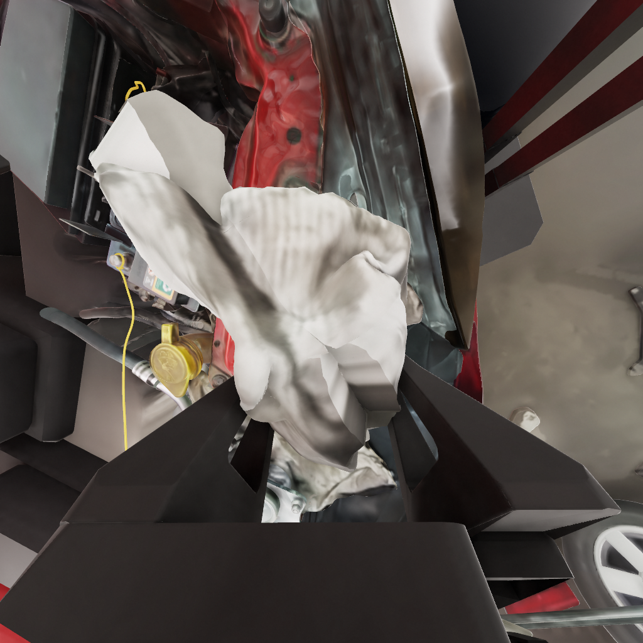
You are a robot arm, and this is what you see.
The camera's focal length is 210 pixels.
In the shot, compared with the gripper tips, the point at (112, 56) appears higher.
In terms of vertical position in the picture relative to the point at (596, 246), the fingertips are further down.
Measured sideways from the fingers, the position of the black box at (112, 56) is 257 mm to the left.
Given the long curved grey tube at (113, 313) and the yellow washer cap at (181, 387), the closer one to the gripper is the yellow washer cap.
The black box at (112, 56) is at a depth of 248 mm.
